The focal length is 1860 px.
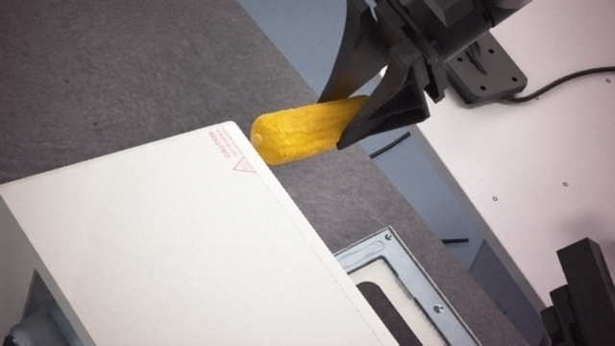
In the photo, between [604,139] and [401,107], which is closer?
[401,107]

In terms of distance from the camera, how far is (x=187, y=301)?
1265 mm

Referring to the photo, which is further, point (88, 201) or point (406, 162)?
point (406, 162)

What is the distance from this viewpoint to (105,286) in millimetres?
1254

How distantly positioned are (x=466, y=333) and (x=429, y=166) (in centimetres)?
136.4

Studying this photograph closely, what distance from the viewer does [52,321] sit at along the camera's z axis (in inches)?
49.95

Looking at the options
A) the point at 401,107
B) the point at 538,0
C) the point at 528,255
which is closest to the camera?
the point at 401,107

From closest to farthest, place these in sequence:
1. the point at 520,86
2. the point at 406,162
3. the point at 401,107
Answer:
the point at 401,107 → the point at 520,86 → the point at 406,162

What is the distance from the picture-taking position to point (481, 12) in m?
1.503

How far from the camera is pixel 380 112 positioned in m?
1.517

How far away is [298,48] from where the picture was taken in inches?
115.48

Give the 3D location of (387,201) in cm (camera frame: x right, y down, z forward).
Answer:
(7.2, 2.5, 167.1)

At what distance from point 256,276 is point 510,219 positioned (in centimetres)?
46.1

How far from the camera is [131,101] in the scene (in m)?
1.668

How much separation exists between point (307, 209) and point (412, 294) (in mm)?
178

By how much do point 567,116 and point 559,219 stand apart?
14.1cm

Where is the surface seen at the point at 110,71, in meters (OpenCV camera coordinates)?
(-0.178, -0.092, 1.687)

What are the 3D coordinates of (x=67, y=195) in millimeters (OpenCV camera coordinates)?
(-167, 16, 1300)

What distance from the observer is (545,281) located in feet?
5.443

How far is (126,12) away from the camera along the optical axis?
5.727 ft

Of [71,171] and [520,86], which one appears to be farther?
[520,86]

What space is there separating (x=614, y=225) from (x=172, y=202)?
0.558m

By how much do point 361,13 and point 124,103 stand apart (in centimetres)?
28.8
